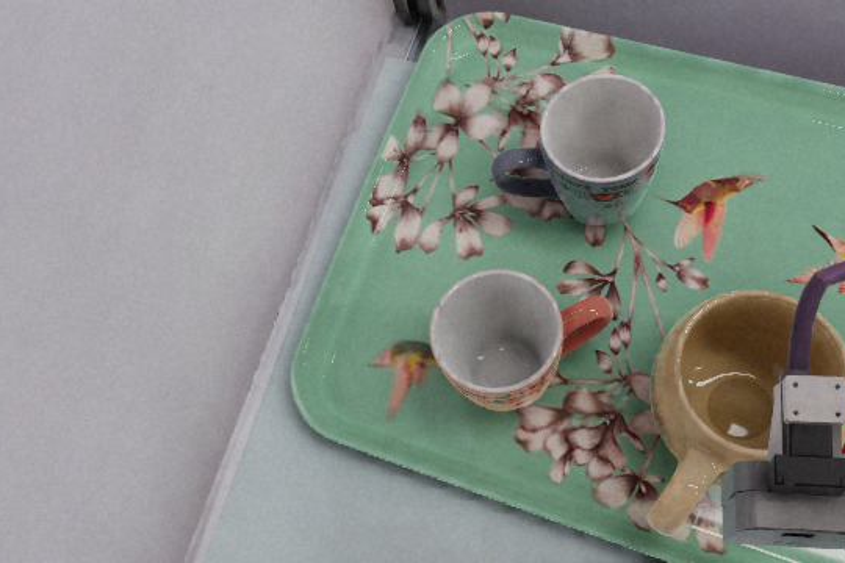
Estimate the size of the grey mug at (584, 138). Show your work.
Real size ≈ 7.8 cm
Edges: (560, 200), (611, 73)
Size in pixels = √((611 − 560)² + (200 − 73)²) = 137 px
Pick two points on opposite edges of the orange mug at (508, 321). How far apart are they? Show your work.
Real size ≈ 6.9 cm
Edges: (463, 278), (557, 368)
Size in pixels = √((557 − 463)² + (368 − 278)²) = 130 px
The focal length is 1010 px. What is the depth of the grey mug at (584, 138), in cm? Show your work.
Depth = focal length × real size / size in pixels = 1010 × 7.8 / 137 = 57.5 cm
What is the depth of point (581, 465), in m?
0.591
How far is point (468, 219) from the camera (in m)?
0.658
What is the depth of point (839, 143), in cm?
63.4
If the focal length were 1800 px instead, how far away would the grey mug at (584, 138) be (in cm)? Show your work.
Depth = focal length × real size / size in pixels = 1800 × 7.8 / 137 = 102.5 cm
